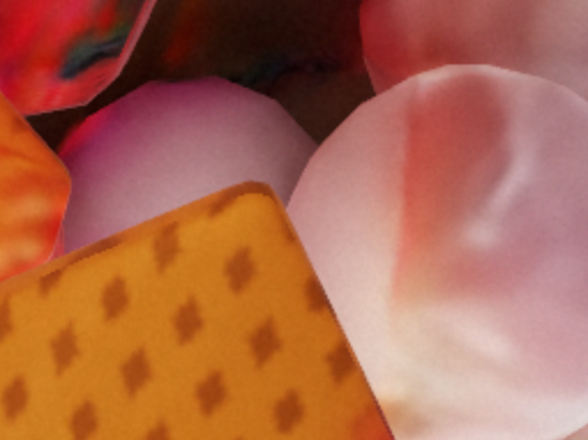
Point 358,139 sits 12.2 inches from the camera.
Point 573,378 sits 11.9 inches from the camera.
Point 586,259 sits 11.6 inches from the camera.
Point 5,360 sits 6.4 inches from the camera.
